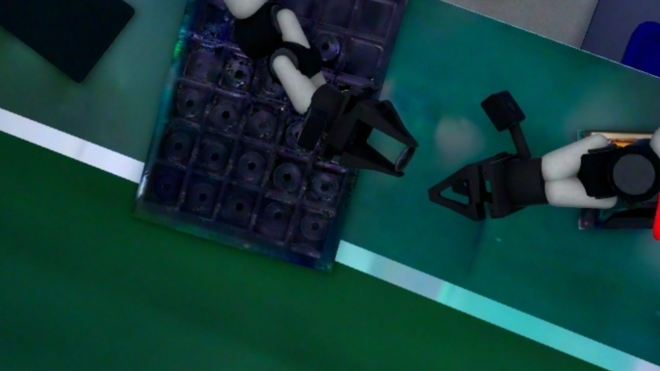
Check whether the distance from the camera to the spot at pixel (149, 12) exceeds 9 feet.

No

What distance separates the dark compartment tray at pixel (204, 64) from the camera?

The dark compartment tray at pixel (204, 64) has a depth from the camera of 5.9 feet.

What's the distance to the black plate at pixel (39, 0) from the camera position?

The black plate at pixel (39, 0) appears at a camera distance of 6.0 feet.

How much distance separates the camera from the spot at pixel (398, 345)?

The distance from the camera to the spot at pixel (398, 345) is 5.7 feet.

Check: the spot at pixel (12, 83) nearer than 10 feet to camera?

Yes

